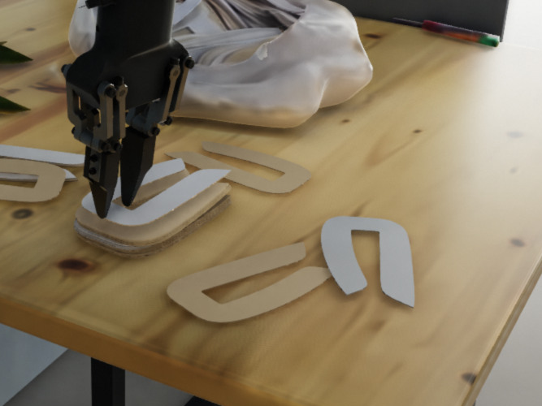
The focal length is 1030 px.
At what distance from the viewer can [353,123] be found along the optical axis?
0.99 meters

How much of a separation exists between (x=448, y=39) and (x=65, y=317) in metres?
0.74

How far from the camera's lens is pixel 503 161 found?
924mm

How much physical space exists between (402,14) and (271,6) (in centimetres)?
27.2

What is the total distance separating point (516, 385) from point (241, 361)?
132.3 cm

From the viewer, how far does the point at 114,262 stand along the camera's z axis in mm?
720

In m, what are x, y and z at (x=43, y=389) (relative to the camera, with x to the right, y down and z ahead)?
(-0.387, 0.317, 1.741)

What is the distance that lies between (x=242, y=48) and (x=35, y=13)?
396 millimetres

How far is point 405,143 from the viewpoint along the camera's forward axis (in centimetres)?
95.0

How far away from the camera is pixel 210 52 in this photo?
974mm

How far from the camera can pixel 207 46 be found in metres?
0.98

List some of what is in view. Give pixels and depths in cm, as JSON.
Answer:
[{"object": "white bag", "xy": [311, 82], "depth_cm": 94.5}]

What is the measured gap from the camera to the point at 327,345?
64.5 centimetres

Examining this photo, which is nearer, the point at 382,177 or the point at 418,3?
the point at 382,177

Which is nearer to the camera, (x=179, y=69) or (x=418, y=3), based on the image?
(x=179, y=69)

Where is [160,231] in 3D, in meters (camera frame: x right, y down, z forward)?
(-0.079, 0.020, 0.733)

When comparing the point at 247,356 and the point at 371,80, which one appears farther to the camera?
the point at 371,80

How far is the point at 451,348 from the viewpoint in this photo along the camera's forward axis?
65.1 centimetres
